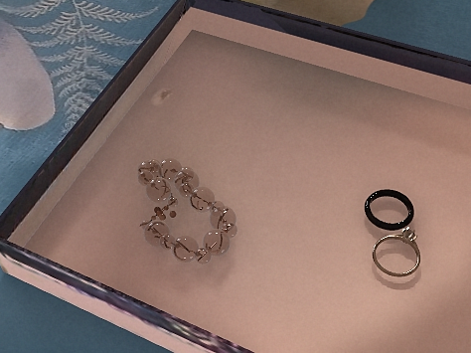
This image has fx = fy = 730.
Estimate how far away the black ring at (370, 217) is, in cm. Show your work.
Physical size ≈ 2.2 cm
Edge pixels: (364, 209), (414, 209)
Apparent size = 414 − 364 = 50 px
Distance from the camera = focal length × physical size / apparent size = 730 × 2.2 / 50 = 32.1 cm
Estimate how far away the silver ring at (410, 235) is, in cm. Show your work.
Physical size ≈ 2.1 cm
Edge pixels: (375, 264), (418, 247)
Apparent size = √((418 − 375)² + (264 − 247)²) = 46 px
Distance from the camera = focal length × physical size / apparent size = 730 × 2.1 / 46 = 33.3 cm
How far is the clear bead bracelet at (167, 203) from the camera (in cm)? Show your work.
Physical size ≈ 5.5 cm
Edge pixels: (137, 173), (219, 255)
Apparent size = √((219 − 137)² + (255 − 173)²) = 116 px
Distance from the camera = focal length × physical size / apparent size = 730 × 5.5 / 116 = 34.6 cm
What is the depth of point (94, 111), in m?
0.361
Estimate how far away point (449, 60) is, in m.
0.361
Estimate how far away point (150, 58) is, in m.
0.397
